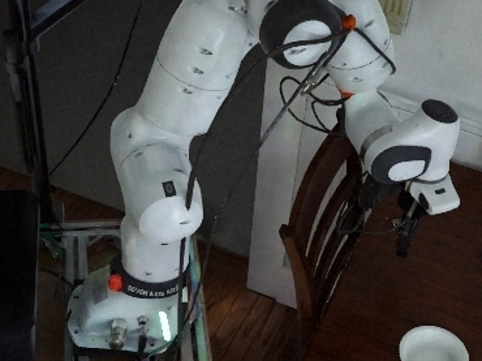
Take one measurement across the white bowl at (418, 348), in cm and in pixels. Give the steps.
Actual size ≈ 13.6 cm
Edges: (399, 355), (468, 355)
Apparent size = 468 - 399 = 69 px
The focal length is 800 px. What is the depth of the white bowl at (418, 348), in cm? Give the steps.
Distance from the camera = focal length * actual size / apparent size = 800 * 13.6 / 69 = 157.7 cm
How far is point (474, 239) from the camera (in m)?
1.821
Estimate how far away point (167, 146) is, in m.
1.201
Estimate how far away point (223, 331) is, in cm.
246.8
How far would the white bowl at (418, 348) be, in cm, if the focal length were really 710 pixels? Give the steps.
Distance from the camera = focal length * actual size / apparent size = 710 * 13.6 / 69 = 139.9 cm
